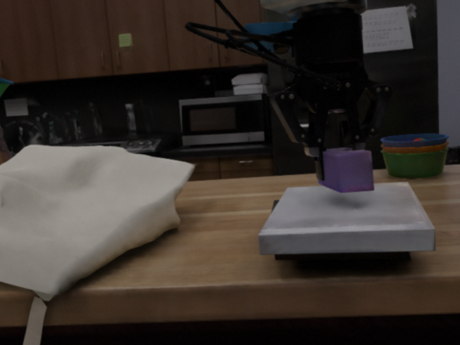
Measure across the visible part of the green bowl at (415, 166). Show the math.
Real size ≈ 10.4 cm
Edge pixels: (385, 164), (445, 162)
Size in pixels = √((445 - 385)² + (164 - 162)²) = 60 px
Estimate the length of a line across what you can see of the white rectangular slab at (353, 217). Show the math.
Real size ≈ 15.0 cm
Edge pixels: (267, 220), (427, 216)
Size in pixels = √((427 - 267)² + (220 - 216)²) = 160 px
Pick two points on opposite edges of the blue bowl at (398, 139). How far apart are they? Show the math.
Real size ≈ 11.2 cm
Edge pixels: (382, 142), (446, 139)
Size in pixels = √((446 - 382)² + (142 - 139)²) = 64 px
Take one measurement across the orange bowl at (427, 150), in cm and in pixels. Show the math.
Real size ≈ 11.0 cm
Edge pixels: (382, 149), (446, 146)
Size in pixels = √((446 - 382)² + (149 - 146)²) = 64 px
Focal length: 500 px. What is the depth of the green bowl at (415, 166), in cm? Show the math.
Depth = focal length × real size / size in pixels = 500 × 10.4 / 60 = 86.7 cm
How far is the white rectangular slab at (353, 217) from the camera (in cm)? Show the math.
Depth = focal length × real size / size in pixels = 500 × 15.0 / 160 = 46.9 cm
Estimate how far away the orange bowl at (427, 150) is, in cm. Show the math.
Depth = focal length × real size / size in pixels = 500 × 11.0 / 64 = 85.9 cm
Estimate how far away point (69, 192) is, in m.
0.688
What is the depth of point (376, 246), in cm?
42.7
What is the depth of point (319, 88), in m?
0.533
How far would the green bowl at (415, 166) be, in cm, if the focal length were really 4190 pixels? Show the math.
Depth = focal length × real size / size in pixels = 4190 × 10.4 / 60 = 726.3 cm
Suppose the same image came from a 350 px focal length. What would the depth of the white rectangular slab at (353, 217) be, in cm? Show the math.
Depth = focal length × real size / size in pixels = 350 × 15.0 / 160 = 32.8 cm
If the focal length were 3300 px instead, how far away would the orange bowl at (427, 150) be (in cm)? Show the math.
Depth = focal length × real size / size in pixels = 3300 × 11.0 / 64 = 567.2 cm
